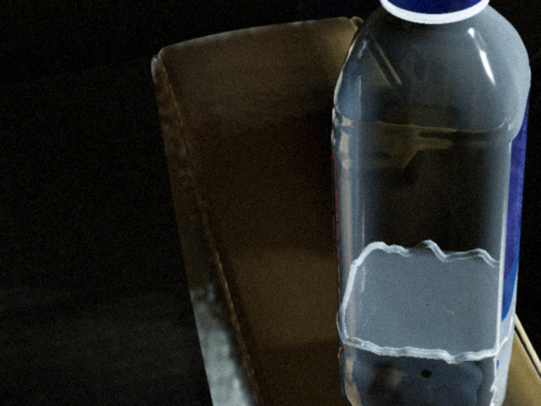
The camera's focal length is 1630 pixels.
1. closer to camera: the point at [90, 214] or the point at [299, 352]?
point at [299, 352]
2. So how far away from us is the point at [139, 391] in this picture? Report lengths in m.
1.61
3. How much extra depth does the point at [17, 43] have over the point at [256, 192]? Report lengths in m.
1.48
4. Say how far the point at [256, 192] is from the point at [325, 171]. Report lengths in m.
0.03
